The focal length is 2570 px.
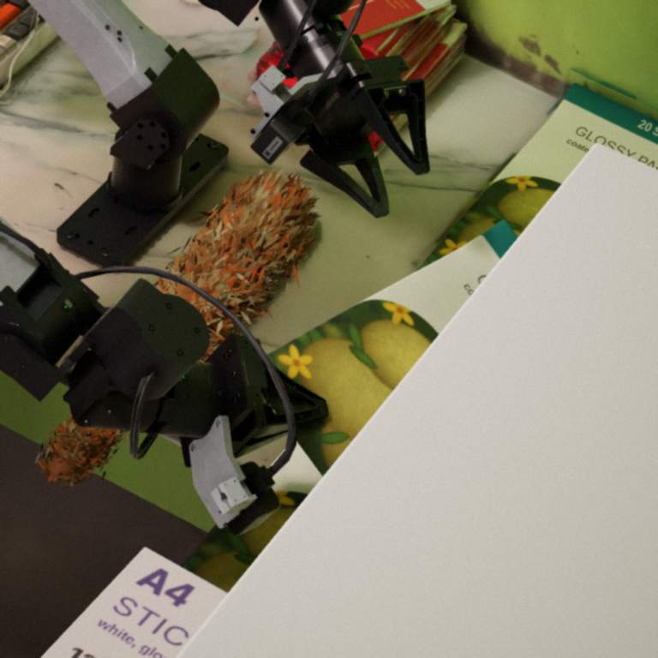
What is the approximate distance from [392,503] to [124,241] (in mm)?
1161

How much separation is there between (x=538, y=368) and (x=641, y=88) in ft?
4.233

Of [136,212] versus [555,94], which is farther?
[555,94]

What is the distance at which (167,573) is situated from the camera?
6.069 ft

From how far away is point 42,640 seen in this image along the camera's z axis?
10.257ft

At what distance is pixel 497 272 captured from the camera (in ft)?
4.300

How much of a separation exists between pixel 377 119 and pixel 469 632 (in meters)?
0.990

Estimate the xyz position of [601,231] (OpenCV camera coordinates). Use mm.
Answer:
(142, -51, 1343)

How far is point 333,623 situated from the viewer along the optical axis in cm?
113.5

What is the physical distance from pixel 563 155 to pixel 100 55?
0.493 metres

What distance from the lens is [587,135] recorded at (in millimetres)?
2518

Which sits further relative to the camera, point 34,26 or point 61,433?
point 34,26

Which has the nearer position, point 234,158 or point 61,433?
point 61,433

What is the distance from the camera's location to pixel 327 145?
2152 mm

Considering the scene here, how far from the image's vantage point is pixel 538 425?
123.7 centimetres

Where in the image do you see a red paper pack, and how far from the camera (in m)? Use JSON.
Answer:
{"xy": [401, 36], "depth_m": 2.466}

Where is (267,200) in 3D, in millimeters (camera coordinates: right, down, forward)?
(-55, -115, 2296)

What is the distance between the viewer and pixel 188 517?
3.283m
